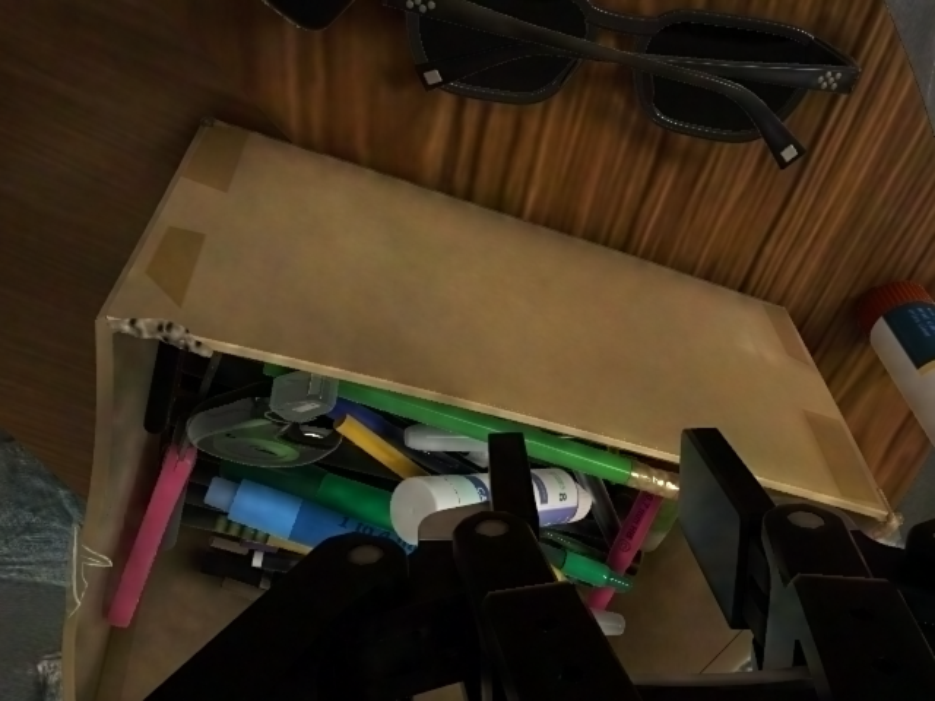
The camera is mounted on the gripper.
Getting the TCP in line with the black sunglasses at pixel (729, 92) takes 0.048 m to the right and 0.073 m up.
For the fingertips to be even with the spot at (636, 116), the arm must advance 0.136 m.
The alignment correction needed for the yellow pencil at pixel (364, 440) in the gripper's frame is 0.061 m to the left and 0.040 m down.
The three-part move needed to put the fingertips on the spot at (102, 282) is 0.163 m to the left, 0.005 m up and 0.157 m forward.
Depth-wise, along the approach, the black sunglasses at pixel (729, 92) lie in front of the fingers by 0.095 m.
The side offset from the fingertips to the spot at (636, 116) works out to 0.030 m to the right.
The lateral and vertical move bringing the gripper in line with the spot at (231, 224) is 0.093 m to the left and 0.038 m up.
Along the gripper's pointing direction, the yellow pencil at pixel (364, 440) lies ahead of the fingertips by 0.111 m.
